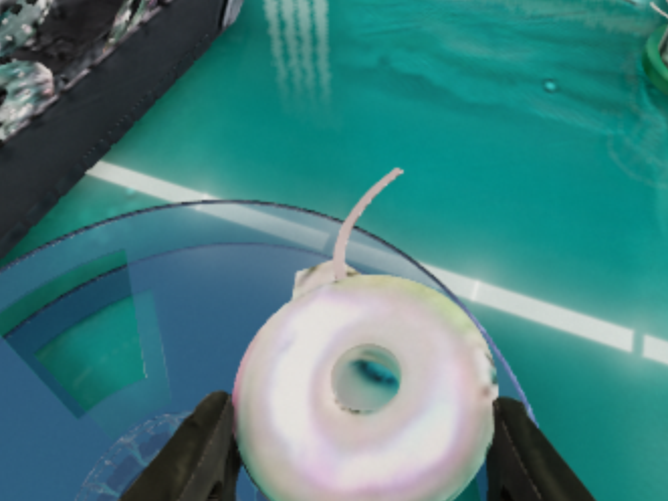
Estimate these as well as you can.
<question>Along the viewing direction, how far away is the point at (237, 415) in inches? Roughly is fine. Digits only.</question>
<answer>4</answer>
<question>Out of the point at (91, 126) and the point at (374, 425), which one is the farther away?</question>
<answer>point at (91, 126)</answer>
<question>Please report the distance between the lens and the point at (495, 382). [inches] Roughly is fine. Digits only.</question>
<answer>4</answer>
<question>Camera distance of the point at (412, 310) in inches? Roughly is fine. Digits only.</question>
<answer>4</answer>
